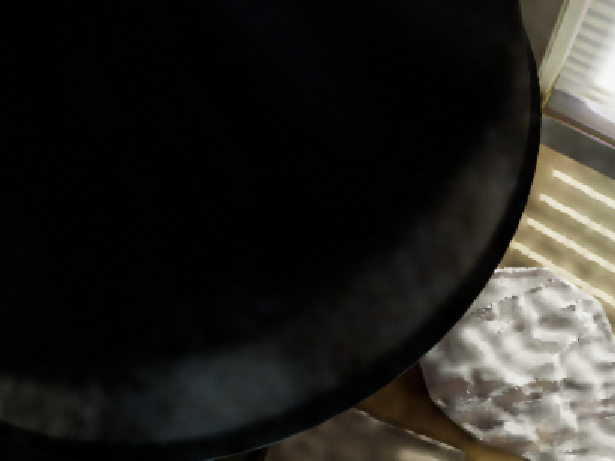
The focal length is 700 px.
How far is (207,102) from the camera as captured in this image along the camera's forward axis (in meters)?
0.124

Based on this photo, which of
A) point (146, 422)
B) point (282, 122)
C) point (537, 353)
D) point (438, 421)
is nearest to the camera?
point (282, 122)

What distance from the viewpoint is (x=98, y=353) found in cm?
13.2

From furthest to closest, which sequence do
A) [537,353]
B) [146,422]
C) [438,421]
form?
[438,421], [537,353], [146,422]

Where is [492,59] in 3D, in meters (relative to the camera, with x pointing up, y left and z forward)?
(0.036, -0.040, 0.146)

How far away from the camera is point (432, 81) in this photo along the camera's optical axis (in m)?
0.136

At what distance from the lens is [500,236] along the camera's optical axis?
0.177m

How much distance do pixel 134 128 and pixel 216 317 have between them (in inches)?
1.47

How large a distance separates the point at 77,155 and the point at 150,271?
0.024 meters

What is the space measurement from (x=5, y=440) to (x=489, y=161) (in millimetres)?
982

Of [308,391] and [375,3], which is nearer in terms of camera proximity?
[375,3]

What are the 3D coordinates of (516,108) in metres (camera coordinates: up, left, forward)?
(0.029, -0.050, 0.164)

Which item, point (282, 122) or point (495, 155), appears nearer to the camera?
point (282, 122)

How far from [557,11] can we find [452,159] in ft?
1.381

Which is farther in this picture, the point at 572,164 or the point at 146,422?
the point at 572,164

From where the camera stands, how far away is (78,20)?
4.77 inches

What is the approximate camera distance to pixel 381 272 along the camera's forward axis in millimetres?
141

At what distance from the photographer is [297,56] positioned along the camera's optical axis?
5.02 inches

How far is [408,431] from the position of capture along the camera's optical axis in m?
0.641

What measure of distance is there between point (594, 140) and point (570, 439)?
0.300 m

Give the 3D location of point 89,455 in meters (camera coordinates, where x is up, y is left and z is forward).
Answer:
(-0.054, 0.052, 0.171)

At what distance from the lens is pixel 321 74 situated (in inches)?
5.06

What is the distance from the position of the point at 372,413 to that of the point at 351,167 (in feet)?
1.846
